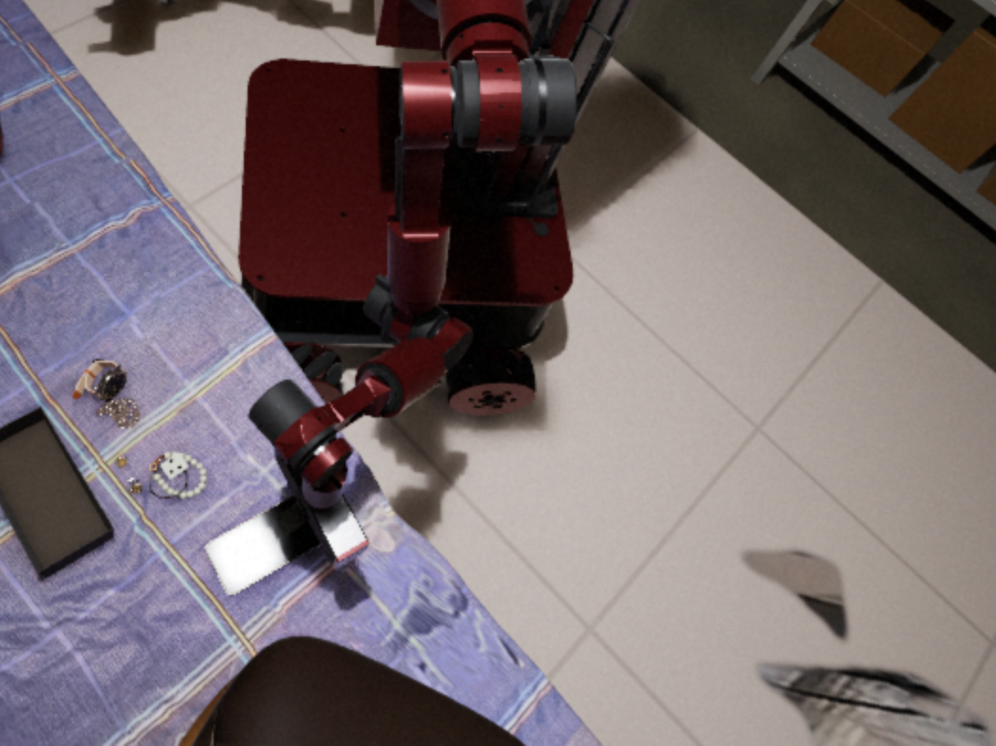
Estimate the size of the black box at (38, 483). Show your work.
True span: about 20.9 cm
Edges: (6, 425), (79, 557)
Span in pixels = sqrt((79 - 6)^2 + (557 - 425)^2) = 151 px
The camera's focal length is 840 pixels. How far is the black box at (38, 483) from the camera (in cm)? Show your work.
Distance from the camera = focal length * true span / span in pixels = 840 * 20.9 / 151 = 116.3 cm
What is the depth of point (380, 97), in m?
1.658
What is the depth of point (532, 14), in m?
1.164
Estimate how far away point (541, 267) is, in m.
1.527
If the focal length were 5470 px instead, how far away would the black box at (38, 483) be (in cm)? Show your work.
Distance from the camera = focal length * true span / span in pixels = 5470 * 20.9 / 151 = 757.1 cm
